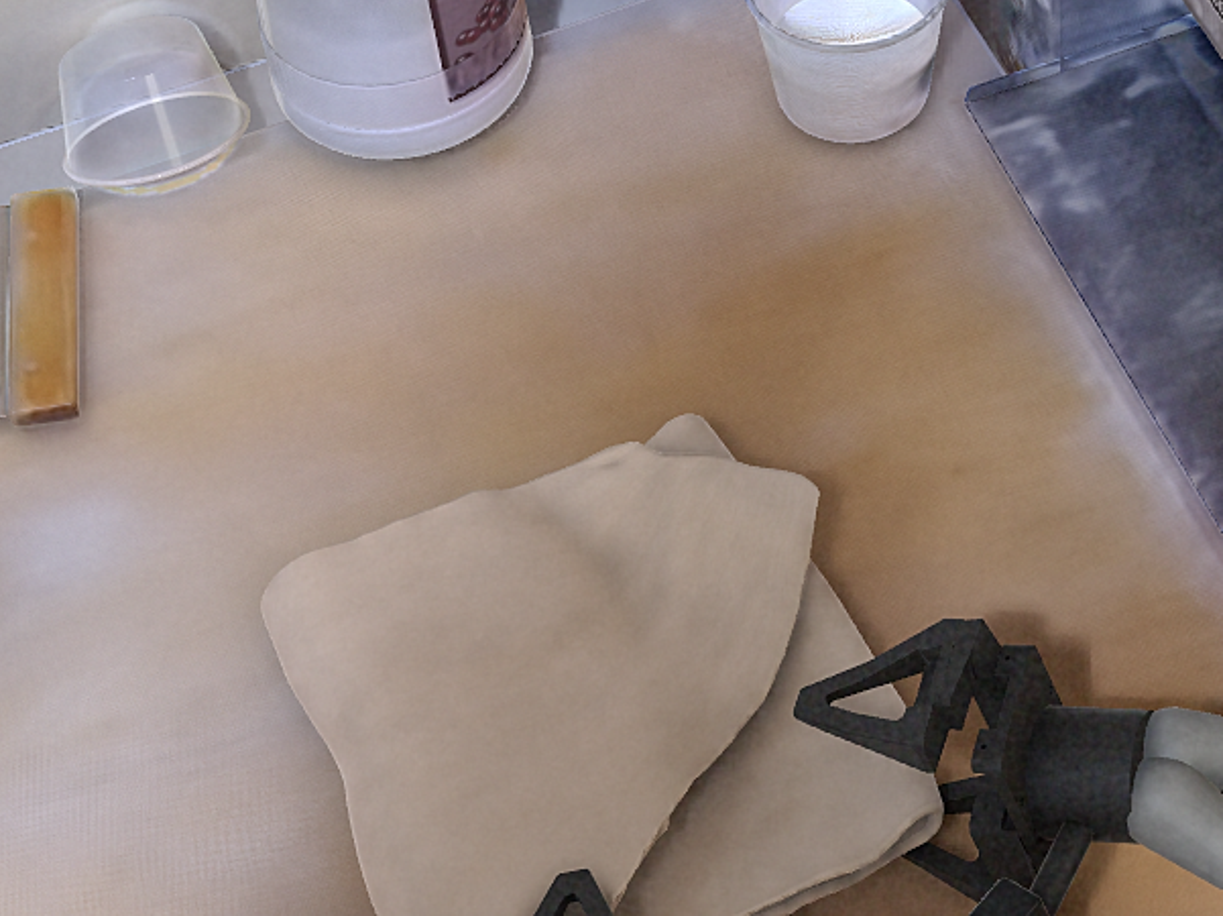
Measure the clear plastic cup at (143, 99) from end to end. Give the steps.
Physical size ≈ 9.1 cm
Edge pixels: (63, 120), (226, 79)
Size in the image = √((226 - 63)² + (120 - 79)²) = 168 px
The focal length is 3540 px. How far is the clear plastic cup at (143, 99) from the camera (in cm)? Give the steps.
Distance from the camera = focal length · physical size / size in the image = 3540 · 9.1 / 168 = 191.8 cm
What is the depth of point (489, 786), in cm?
154.2
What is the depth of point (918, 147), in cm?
185.1
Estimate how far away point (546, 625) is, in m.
1.627
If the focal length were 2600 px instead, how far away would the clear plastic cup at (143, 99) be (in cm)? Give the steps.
Distance from the camera = focal length · physical size / size in the image = 2600 · 9.1 / 168 = 140.8 cm
